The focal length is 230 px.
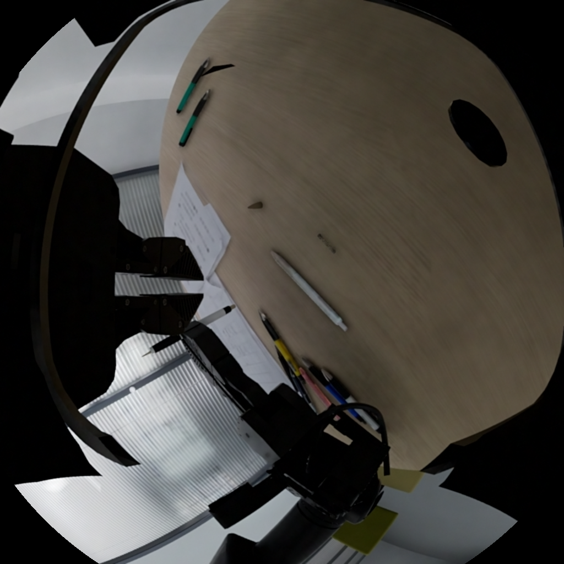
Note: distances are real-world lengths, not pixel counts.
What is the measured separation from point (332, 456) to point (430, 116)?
362mm

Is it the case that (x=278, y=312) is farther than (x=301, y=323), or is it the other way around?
(x=278, y=312)

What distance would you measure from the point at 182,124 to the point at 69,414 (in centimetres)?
48.8

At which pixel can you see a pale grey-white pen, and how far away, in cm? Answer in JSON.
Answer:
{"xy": [294, 274], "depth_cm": 28.0}

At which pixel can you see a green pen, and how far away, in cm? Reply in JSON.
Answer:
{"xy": [201, 70], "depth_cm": 24.1}

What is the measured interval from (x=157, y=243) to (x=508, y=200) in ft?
0.796

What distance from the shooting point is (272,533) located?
7.26 inches

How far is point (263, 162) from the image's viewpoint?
0.253 m

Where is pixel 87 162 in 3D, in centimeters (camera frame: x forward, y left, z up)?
(4.9, 6.3, 3.8)

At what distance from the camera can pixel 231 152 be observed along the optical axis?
0.283 meters

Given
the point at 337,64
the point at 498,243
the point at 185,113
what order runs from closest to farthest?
the point at 498,243, the point at 337,64, the point at 185,113

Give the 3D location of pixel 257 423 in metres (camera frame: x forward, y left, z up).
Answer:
(0.168, 0.020, -0.118)

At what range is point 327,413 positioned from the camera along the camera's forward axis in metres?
0.189

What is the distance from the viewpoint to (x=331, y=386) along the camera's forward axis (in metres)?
0.315

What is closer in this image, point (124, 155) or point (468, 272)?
point (468, 272)

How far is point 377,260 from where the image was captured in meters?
0.205

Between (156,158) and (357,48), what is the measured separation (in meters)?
1.287

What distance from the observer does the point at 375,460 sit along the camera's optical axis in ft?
0.561

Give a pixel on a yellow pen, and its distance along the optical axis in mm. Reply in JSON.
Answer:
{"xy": [285, 354], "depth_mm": 360}

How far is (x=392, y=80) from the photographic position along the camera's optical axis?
12.1 cm
